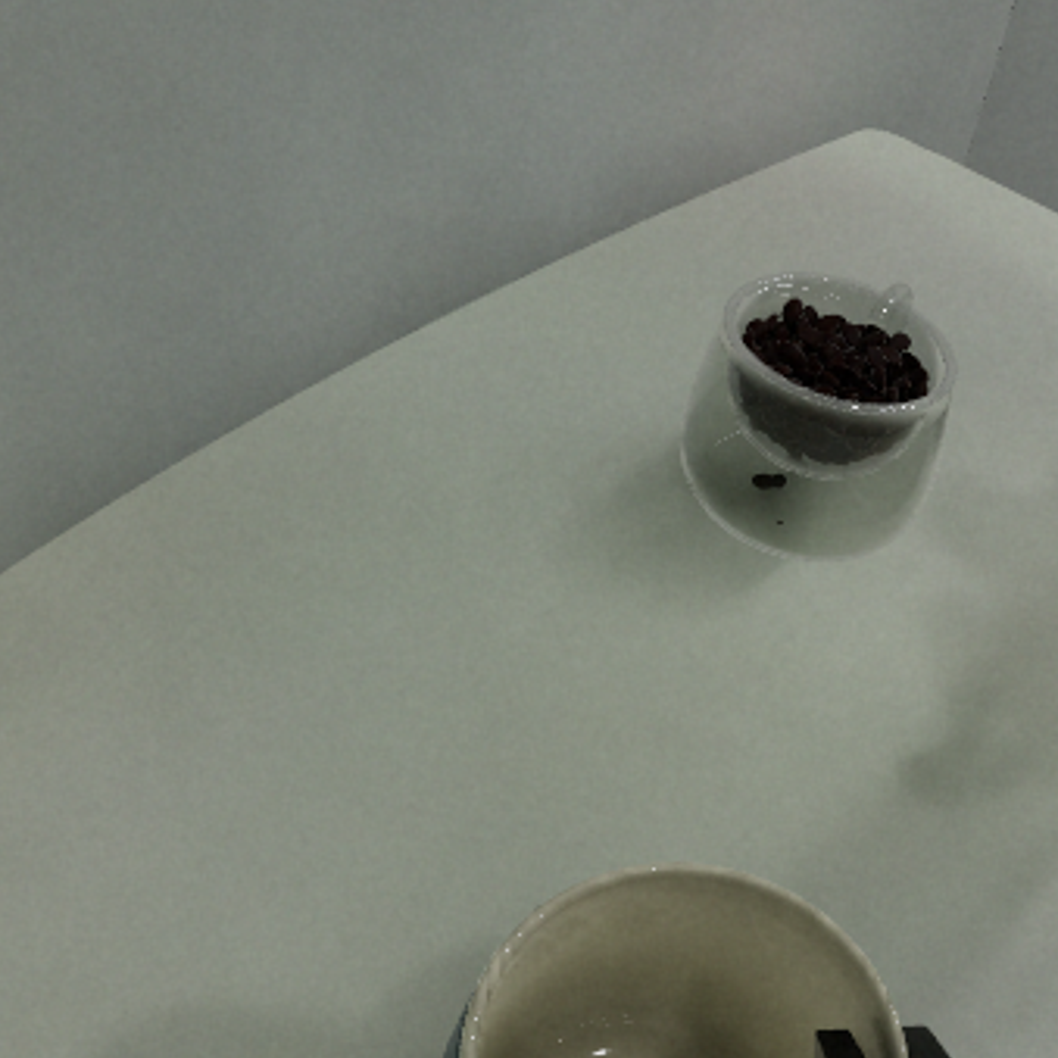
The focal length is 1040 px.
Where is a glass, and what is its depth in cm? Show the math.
Pixel: (784, 466)
Edge pixels: (690, 393), (945, 440)
Apparent size = sqrt((945 - 690)^2 + (440 - 393)^2) = 259 px
True size: about 9.8 cm
Depth = focal length * true size / apparent size = 1040 * 9.8 / 259 = 39.4 cm
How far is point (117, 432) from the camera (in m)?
0.390
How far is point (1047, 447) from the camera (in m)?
0.488
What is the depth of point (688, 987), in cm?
24.0
